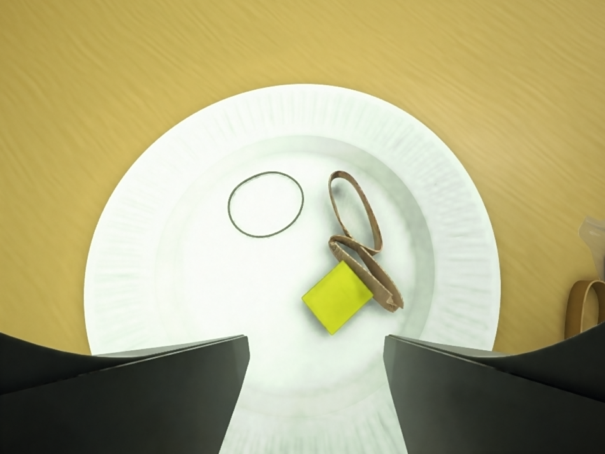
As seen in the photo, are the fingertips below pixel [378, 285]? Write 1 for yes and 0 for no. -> 1
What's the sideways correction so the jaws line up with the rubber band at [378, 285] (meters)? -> right 0.033 meters
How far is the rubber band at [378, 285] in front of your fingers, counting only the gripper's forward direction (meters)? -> 0.048 meters
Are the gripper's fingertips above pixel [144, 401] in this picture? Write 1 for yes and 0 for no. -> 1
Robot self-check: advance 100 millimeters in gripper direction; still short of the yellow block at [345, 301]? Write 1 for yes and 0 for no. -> 0
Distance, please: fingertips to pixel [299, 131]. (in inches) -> 5.1 inches
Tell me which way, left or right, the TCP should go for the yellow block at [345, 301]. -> right
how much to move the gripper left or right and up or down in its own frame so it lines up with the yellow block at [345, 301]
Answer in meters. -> right 0.014 meters; down 0.016 meters
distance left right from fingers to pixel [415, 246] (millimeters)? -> right 59 millimeters
